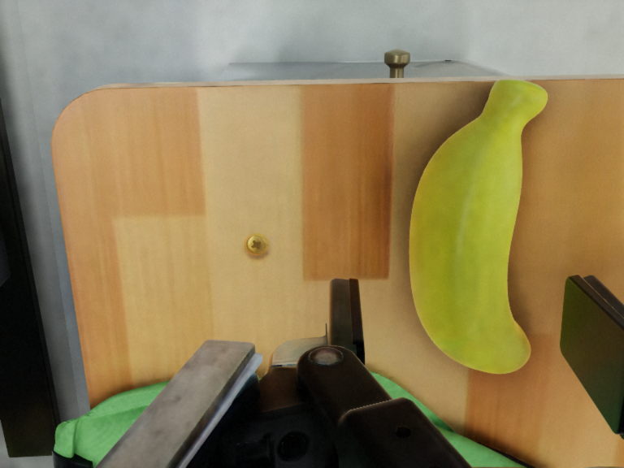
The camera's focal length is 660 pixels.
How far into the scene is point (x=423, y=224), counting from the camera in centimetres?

19.6 cm

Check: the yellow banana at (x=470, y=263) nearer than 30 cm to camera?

yes

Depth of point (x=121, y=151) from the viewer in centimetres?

20.5 cm

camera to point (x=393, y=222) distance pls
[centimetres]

21.8 cm

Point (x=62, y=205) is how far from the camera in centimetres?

21.0 cm

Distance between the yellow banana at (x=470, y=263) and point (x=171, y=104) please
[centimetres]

10.1 cm

